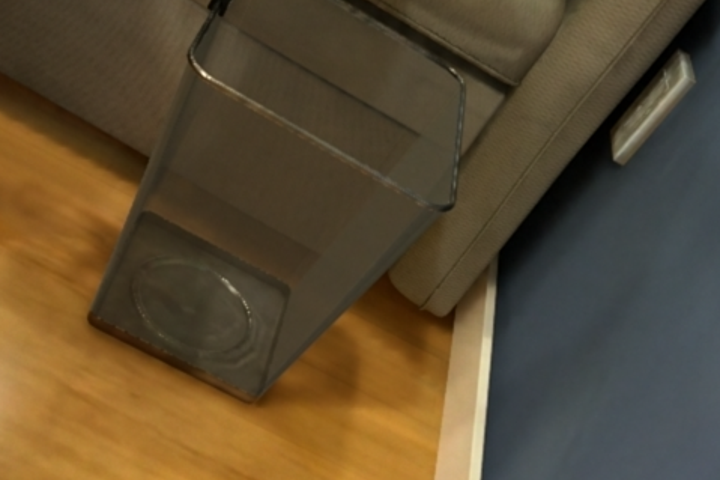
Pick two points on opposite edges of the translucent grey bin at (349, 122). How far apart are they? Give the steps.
True span ≈ 41.8 cm
Opposite edges: (196, 378), (374, 21)
Span in the image = √((374 - 196)² + (378 - 21)²) = 399 px
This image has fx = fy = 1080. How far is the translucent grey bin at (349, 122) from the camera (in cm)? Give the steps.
Distance from the camera = focal length × true span / span in the image = 1080 × 41.8 / 399 = 113.1 cm
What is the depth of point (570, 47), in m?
1.166
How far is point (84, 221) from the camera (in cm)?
123.7
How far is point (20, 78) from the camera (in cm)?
132.8
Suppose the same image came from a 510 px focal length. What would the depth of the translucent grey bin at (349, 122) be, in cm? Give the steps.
Distance from the camera = focal length × true span / span in the image = 510 × 41.8 / 399 = 53.4 cm
